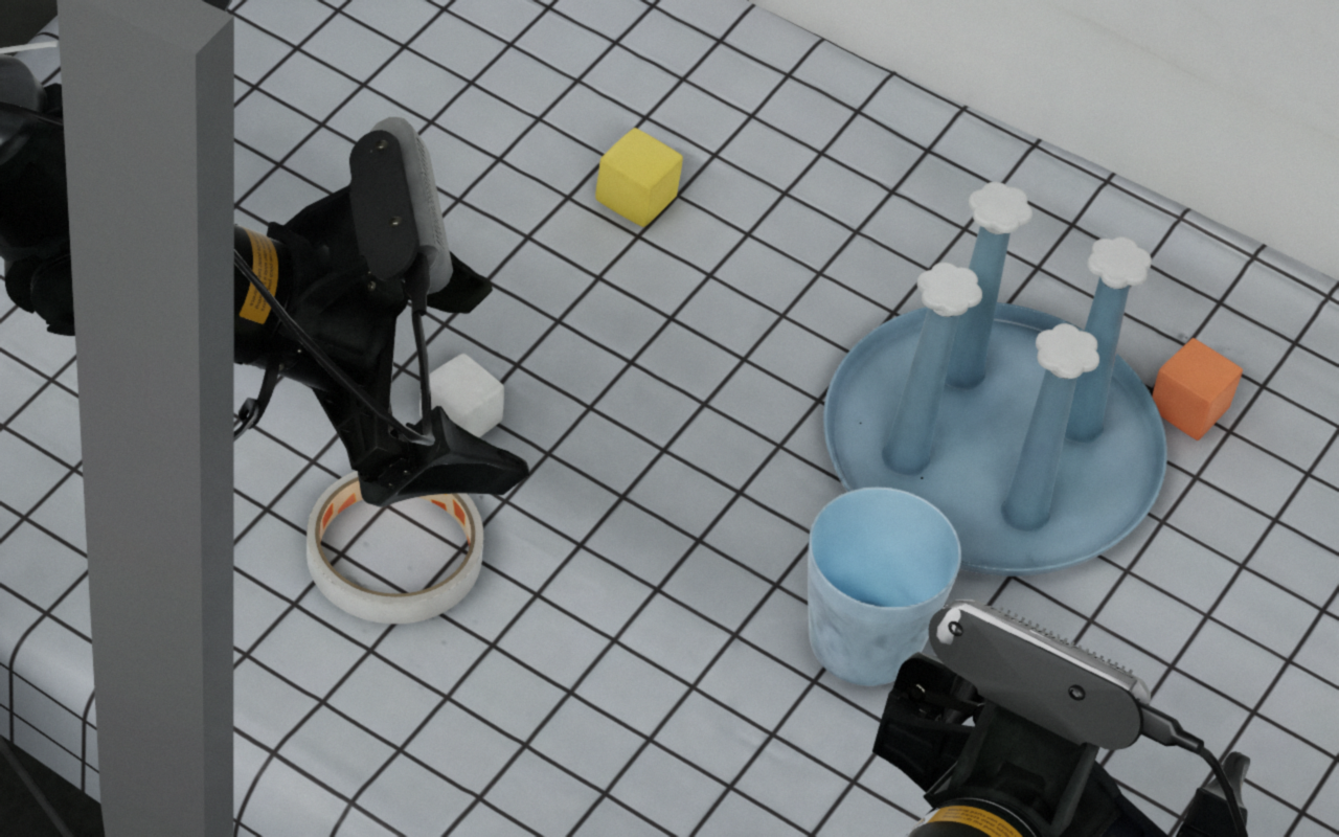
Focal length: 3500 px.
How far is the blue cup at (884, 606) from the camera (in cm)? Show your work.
Actual size ≈ 9.9 cm
Edges: (884, 487), (884, 683)
Size in the image = 683 - 487 = 196 px
Distance = focal length · actual size / size in the image = 3500 · 9.9 / 196 = 176.8 cm
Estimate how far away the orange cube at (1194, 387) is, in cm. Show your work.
Actual size ≈ 4.6 cm
Edges: (1171, 423), (1218, 352)
Size in the image = √((1218 - 1171)² + (423 - 352)²) = 85 px
Distance = focal length · actual size / size in the image = 3500 · 4.6 / 85 = 189.4 cm
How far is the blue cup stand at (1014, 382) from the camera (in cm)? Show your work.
Actual size ≈ 16.9 cm
Edges: (910, 311), (1162, 483)
Size in the image = √((1162 - 910)² + (483 - 311)²) = 305 px
Distance = focal length · actual size / size in the image = 3500 · 16.9 / 305 = 193.9 cm
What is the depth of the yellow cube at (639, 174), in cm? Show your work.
Actual size ≈ 4.7 cm
Edges: (616, 213), (660, 141)
Size in the image = √((660 - 616)² + (213 - 141)²) = 84 px
Distance = focal length · actual size / size in the image = 3500 · 4.7 / 84 = 195.8 cm
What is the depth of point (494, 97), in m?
2.00
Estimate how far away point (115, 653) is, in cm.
132.0
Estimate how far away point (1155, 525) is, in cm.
184.4
